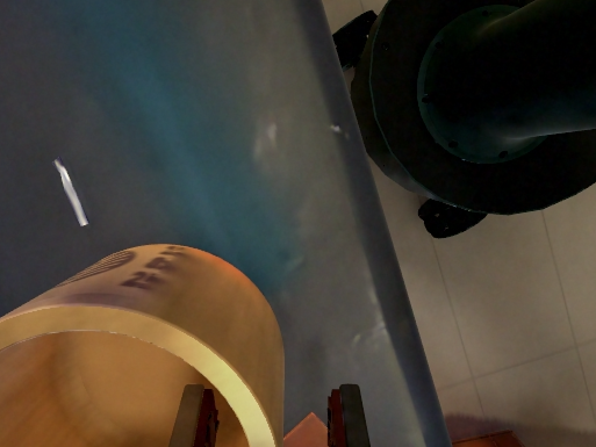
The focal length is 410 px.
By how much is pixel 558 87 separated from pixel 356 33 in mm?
489

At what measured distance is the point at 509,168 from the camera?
706 mm

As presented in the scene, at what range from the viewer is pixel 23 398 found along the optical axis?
0.417ft

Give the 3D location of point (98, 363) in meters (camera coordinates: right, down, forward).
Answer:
(-0.072, 0.051, 0.149)

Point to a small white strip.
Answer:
[73, 200]

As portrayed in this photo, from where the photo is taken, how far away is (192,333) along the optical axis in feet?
0.296

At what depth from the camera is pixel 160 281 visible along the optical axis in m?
0.108

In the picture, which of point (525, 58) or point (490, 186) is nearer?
point (525, 58)

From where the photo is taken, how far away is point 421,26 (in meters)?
0.663

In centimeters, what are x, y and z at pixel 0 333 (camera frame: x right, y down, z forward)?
(-6.4, 2.4, 8.9)

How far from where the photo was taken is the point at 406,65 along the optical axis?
67.3 centimetres

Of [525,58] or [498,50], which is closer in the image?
[525,58]

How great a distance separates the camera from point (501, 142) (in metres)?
0.645

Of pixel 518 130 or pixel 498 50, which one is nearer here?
pixel 498 50

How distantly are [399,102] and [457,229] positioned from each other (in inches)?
12.21

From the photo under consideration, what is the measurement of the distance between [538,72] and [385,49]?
12.11 inches

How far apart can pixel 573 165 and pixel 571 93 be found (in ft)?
1.206

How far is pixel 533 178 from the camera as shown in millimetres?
710
